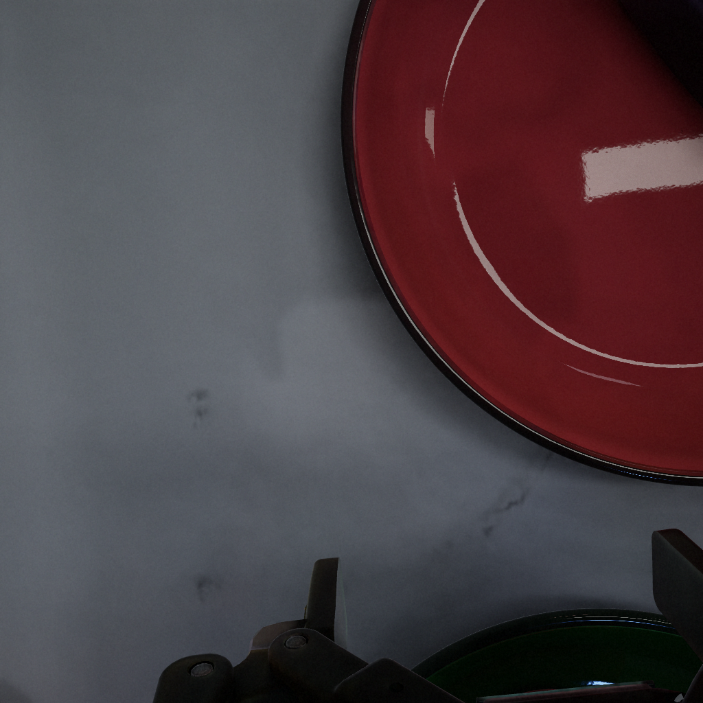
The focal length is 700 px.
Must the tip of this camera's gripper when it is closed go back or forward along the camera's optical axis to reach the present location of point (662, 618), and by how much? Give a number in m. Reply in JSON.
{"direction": "forward", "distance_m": 0.043}

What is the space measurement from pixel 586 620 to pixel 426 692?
150 millimetres

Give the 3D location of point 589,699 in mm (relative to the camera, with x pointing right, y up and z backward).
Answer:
(41, -60, -121)

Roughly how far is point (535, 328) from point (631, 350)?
0.04 metres

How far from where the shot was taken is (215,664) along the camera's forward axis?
13.8cm

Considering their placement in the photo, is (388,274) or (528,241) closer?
(388,274)

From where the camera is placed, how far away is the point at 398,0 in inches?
9.59

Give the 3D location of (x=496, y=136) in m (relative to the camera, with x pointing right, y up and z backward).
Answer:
(0.055, 0.081, -0.265)

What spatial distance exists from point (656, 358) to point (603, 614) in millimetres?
96

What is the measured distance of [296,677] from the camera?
13.3 cm

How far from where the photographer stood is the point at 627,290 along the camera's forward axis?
0.26m

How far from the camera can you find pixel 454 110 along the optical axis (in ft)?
0.88

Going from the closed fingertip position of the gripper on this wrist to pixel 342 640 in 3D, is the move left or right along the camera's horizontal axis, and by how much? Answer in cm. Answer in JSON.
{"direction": "left", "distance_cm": 4.2}

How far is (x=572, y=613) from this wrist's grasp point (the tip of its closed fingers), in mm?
67

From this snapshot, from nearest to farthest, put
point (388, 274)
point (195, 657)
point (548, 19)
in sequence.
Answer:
point (195, 657), point (388, 274), point (548, 19)

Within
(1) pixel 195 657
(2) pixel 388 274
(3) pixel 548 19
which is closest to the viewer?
(1) pixel 195 657

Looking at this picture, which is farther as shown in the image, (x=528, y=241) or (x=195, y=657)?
(x=528, y=241)

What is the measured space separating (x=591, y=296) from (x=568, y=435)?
0.06 meters

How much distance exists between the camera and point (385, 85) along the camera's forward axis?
0.819 feet

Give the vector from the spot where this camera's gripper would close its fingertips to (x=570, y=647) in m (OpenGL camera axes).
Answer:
(0.044, -0.052, -0.070)

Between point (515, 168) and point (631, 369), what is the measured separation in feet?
0.29

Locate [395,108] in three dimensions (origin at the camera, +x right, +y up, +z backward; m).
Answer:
(0.016, 0.089, -0.256)

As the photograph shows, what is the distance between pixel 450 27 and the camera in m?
0.26

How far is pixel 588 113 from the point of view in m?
0.26

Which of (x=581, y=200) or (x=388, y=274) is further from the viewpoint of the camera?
(x=581, y=200)

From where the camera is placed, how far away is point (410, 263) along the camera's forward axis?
0.25 metres

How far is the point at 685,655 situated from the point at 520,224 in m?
0.17
